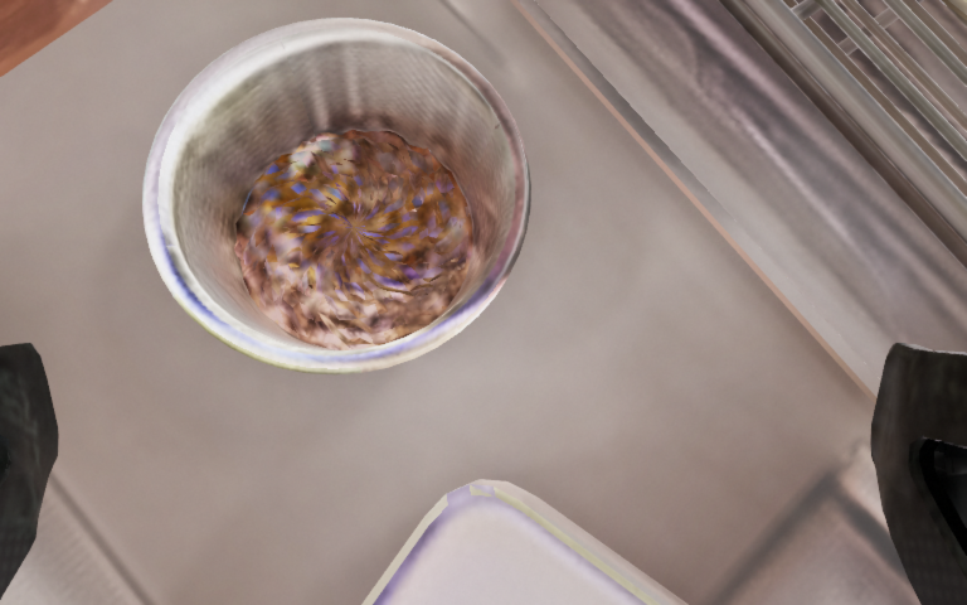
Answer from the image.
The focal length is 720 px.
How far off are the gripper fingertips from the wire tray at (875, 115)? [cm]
roughly 12.8 centimeters
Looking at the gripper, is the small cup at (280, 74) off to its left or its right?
Left, judging by the image.
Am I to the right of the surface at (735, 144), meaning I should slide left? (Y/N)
N
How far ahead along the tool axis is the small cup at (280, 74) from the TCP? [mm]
That'd be 103 millimeters.
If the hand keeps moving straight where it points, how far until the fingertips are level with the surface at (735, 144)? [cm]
Approx. 13.4 centimeters.
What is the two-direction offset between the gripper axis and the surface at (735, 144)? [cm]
The gripper should go 7.5 centimeters to the right and 1.1 centimeters up.
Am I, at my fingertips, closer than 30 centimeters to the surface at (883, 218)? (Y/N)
Y
